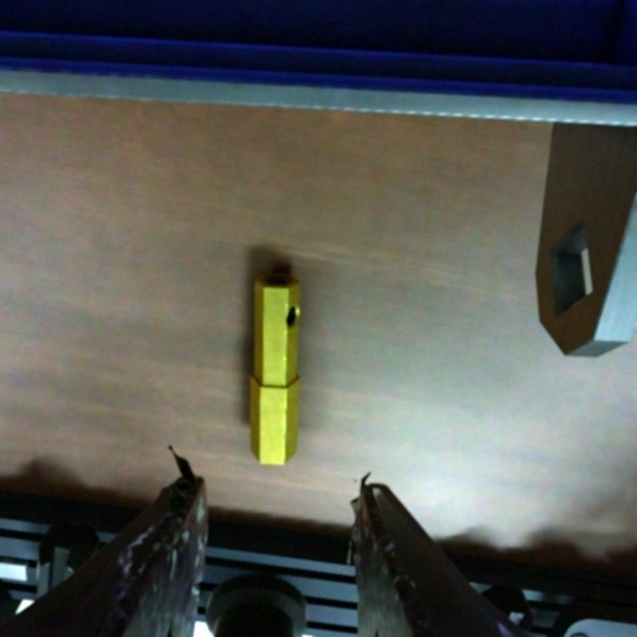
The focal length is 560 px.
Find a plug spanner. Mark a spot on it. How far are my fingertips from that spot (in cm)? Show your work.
Where the fingertips would meet: at (287, 507), depth ~ 9.6 cm
Plug spanner: at (276, 352), depth ~ 23.3 cm
Ahead = object depth - fingertip depth = 23.3 - 9.6 = 13.7 cm
Right of the fingertips ~ -1.2 cm
Down from the fingertips ~ -1.8 cm
Total distance = sqrt(ahead**2 + right**2 + down**2) = sqrt(13.7**2 + (-1.2)**2 + (-1.8)**2) = 13.9 cm
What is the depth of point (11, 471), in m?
0.287
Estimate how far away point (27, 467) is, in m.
0.285
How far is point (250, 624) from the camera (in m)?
0.274
